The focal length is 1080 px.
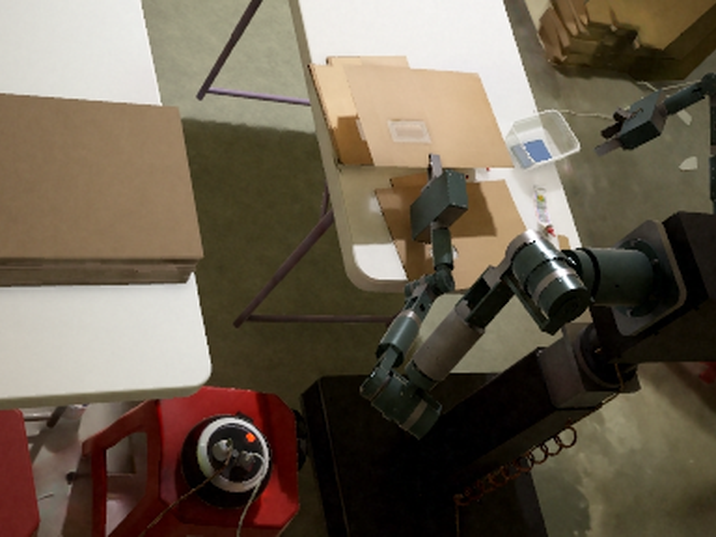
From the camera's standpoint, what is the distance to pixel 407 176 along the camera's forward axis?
7.610ft

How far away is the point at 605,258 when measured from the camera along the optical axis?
169.3 centimetres

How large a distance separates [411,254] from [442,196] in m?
0.160

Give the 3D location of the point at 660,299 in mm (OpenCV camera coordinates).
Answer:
(489, 50, 1726)

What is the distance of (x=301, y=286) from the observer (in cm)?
301.2

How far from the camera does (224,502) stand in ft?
6.799

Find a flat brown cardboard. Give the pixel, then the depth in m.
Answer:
(394,107), 2.253 m

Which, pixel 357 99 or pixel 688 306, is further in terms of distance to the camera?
pixel 357 99

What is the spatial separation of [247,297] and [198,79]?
2.327ft

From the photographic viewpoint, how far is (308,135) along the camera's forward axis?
3.283 m

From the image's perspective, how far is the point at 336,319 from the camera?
2953mm

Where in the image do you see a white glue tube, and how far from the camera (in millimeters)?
[541,194], 2487 millimeters

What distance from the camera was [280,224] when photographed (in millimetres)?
3078

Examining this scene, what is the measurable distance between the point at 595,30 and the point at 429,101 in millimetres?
1880

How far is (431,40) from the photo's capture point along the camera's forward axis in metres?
2.570

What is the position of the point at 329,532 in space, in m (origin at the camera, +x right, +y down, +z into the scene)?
(-0.067, 0.616, 2.524)

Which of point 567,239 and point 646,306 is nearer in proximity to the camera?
point 646,306

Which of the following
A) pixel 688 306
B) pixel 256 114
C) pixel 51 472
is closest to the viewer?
pixel 688 306

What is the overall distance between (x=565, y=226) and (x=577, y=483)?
98.8cm

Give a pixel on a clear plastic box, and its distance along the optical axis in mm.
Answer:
(552, 137), 2602 mm
